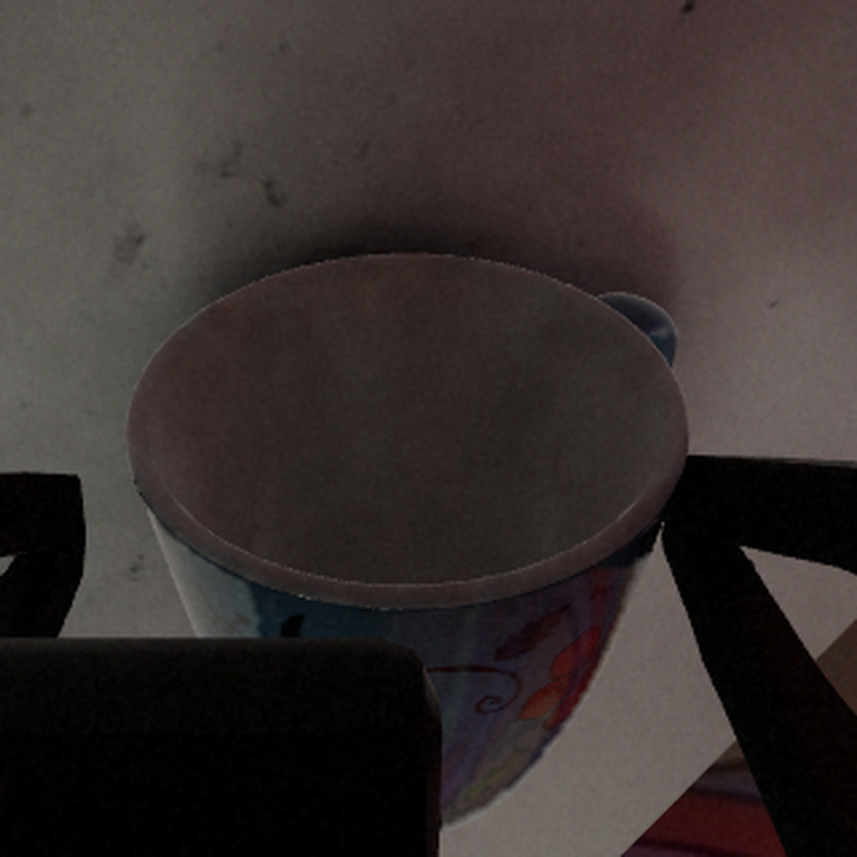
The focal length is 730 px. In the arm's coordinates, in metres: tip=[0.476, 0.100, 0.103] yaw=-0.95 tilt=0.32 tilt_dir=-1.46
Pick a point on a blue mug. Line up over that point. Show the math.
Blue mug: pixel (491, 451)
Going straight down, the gripper lands at: (317, 390)
Error right in the image ≈ 0.035 m
Error up in the image ≈ -0.014 m
Image right, in the arm's axes = (cos(yaw), sin(yaw)) = (cos(-0.95), sin(-0.95)) = (0.582, -0.813)
Image up, in the arm's axes = (-sin(yaw), cos(yaw)) = (0.813, 0.582)
Move = error right · image right + error up · image up = 0.035 · (0.582, -0.813) + (-0.014) · (0.813, 0.582) = (0.009, -0.037) m
Target = tip + move = (0.476, 0.100) + (0.009, -0.037) = (0.485, 0.063) m
Distance to move = √(0.009² + (-0.037)²) = 0.038 m
Lined up to begin with (within 0.02 m)? 0.038 ≥ 0.02, so no
